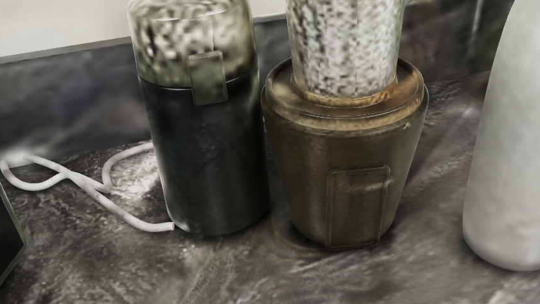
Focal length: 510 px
1. what depth is the white cord located at (75, 177) at
Give it in mm. Tell me briefly.
Depth: 457 millimetres.
2. what depth is the spot at pixel (523, 154) at
Give it in mm. Tell me briefly.
Depth: 293 millimetres.
3. what depth is the dark coffee grinder located at (229, 165) at
Give it in mm. Tell me briefly.
Depth: 359 millimetres.
4. what depth is the spot at pixel (272, 42) at
Give it in mm. Tell me briefly.
Depth: 498 millimetres.
5. what depth is the spot at pixel (63, 47) at
Give it in mm. Tell me briefly.
Depth: 461 millimetres.
6. what depth is the spot at pixel (492, 79) at
Give it in mm. Tell me briefly.
Depth: 300 millimetres.
